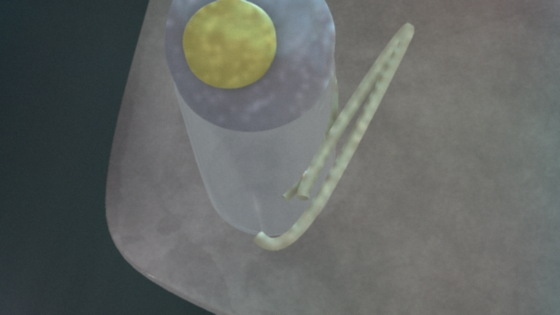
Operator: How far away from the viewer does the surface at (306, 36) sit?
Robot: From where the picture was taken, the surface at (306, 36) is about 46.2 centimetres away.
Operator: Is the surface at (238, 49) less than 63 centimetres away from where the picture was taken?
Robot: Yes
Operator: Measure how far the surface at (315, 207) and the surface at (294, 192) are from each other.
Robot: As the crow flies, the surface at (315, 207) to the surface at (294, 192) is 2.0 centimetres.
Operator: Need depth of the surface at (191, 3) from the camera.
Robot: From the look of it, the surface at (191, 3) is 47.1 centimetres from the camera.
